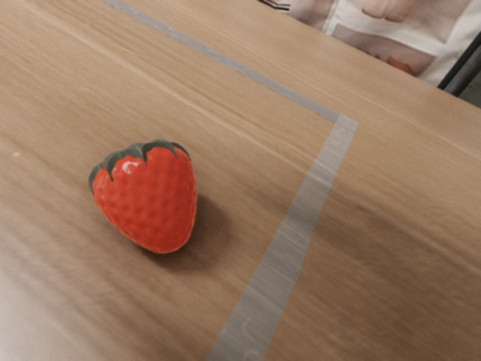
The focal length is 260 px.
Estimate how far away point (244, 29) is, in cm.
34.6
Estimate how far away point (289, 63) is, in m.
0.311
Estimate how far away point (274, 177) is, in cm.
17.6
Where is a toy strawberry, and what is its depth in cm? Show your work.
Pixel: (162, 207)
Edges: (132, 142), (160, 253)
Size in pixels = sqrt((160 - 132)^2 + (253 - 142)^2) = 114 px
Real size: about 4.6 cm
Distance = focal length * real size / size in pixels = 260 * 4.6 / 114 = 10.5 cm
